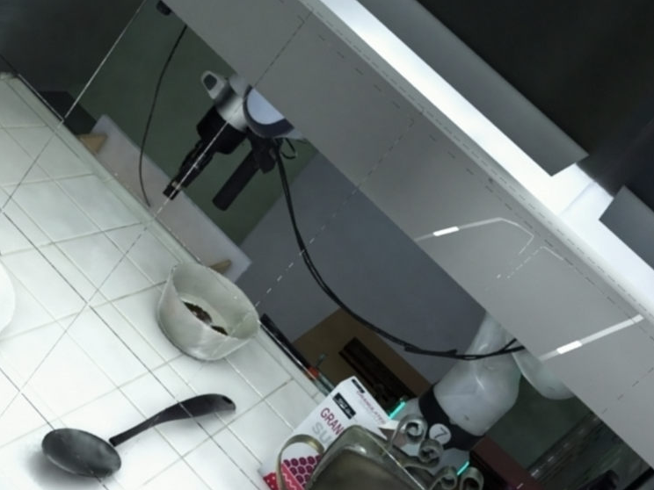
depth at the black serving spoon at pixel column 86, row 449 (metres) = 0.97
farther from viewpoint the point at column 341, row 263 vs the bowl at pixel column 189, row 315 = point at column 341, row 263
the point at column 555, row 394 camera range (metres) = 1.38
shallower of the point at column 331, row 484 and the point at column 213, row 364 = point at column 331, row 484
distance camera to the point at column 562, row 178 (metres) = 0.89
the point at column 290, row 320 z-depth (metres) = 2.82
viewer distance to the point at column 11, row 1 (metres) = 3.02
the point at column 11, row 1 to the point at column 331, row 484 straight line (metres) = 2.53
